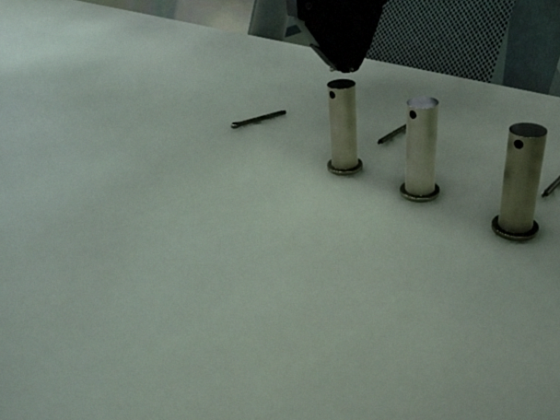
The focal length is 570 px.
Let me know the depth of the spot at x=447, y=289. Measure in cm.
29.4 cm.
I'd like the distance from the camera to the spot at x=262, y=134. Measure in cm.
48.0 cm.
Can you tell how far the spot at x=126, y=350 is from the camera in cm?
28.2 cm.
Can you see whether the spot at x=309, y=134 or the spot at x=374, y=320 is farther from the camera?
The spot at x=309, y=134.
